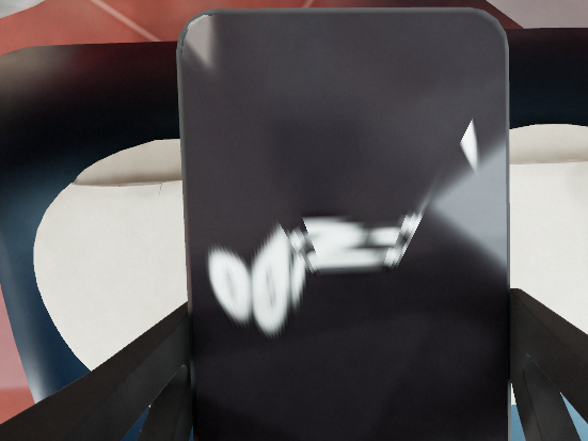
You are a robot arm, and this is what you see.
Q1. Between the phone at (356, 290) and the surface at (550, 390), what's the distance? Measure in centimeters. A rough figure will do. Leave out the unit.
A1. 4

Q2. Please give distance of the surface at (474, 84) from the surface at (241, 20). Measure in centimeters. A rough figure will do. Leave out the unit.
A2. 5

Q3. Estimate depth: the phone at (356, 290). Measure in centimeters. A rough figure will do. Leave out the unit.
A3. 10

